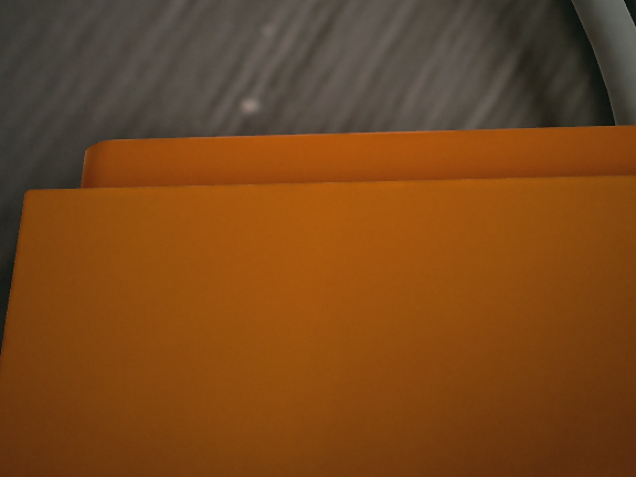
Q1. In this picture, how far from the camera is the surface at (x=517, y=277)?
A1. around 69 mm

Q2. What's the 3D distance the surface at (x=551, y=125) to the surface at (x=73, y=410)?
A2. around 77 mm

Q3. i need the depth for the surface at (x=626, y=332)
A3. around 66 mm

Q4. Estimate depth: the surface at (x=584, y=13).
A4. around 111 mm

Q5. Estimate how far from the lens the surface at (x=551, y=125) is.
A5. around 119 mm

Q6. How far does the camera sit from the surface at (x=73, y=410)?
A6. around 68 mm

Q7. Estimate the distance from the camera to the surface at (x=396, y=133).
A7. around 78 mm

